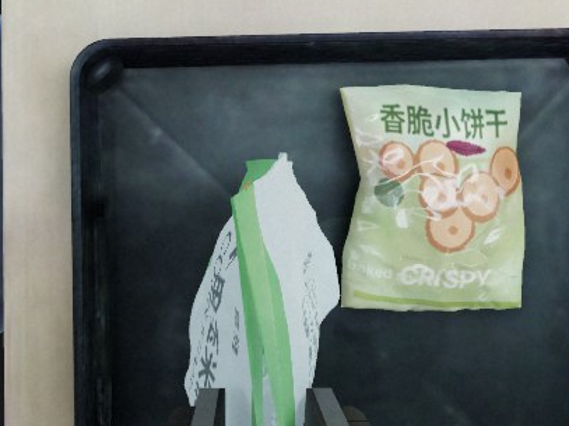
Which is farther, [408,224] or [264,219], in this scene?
[408,224]

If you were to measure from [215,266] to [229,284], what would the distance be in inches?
1.06

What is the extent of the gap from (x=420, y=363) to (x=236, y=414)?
0.19 m

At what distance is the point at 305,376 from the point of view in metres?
0.17

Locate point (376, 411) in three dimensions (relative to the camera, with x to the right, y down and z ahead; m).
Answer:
(0.048, 0.103, 0.343)

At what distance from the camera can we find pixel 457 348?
0.34 m

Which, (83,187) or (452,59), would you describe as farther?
(452,59)

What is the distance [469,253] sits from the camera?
12.45 inches

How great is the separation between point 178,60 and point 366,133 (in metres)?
0.10

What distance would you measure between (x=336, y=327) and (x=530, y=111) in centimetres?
15.5

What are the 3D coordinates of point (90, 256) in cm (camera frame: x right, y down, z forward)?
(-9.5, 2.1, 30.6)

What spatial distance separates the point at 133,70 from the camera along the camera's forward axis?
0.33m

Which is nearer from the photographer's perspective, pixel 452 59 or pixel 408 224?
pixel 408 224

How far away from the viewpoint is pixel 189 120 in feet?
1.08

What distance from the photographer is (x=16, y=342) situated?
1.082 feet

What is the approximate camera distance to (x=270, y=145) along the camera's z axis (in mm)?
333

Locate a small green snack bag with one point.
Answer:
(420,173)

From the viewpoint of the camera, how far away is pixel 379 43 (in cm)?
30.7
